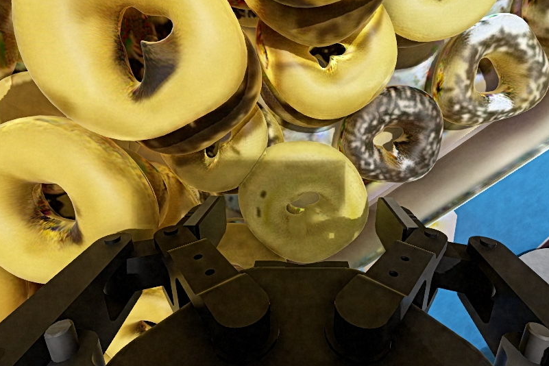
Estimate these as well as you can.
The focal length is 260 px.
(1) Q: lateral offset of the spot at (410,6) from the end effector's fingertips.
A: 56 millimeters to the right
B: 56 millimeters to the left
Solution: A
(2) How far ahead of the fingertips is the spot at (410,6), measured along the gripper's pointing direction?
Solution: 10 millimeters
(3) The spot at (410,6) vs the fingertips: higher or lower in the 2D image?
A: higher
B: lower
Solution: A
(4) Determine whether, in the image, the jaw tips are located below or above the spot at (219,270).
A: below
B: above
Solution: B
